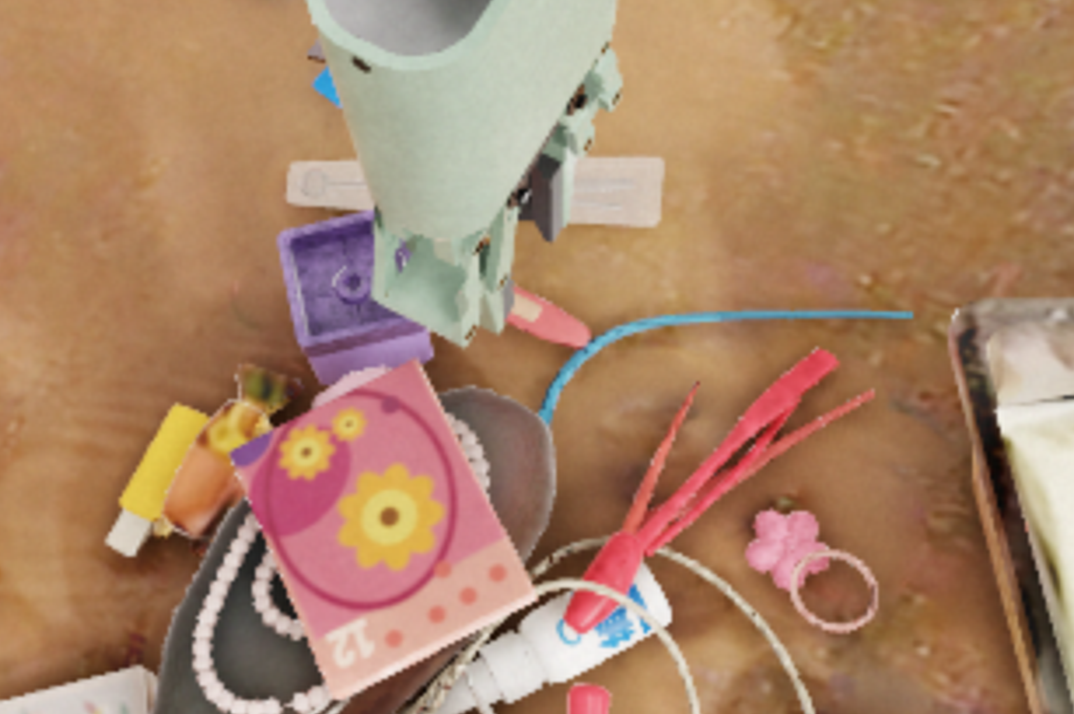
For the pink flowered square @ 397,512, the width is 3 inches.
Looking through the camera, the pink flowered square @ 397,512 is about 18 inches away.
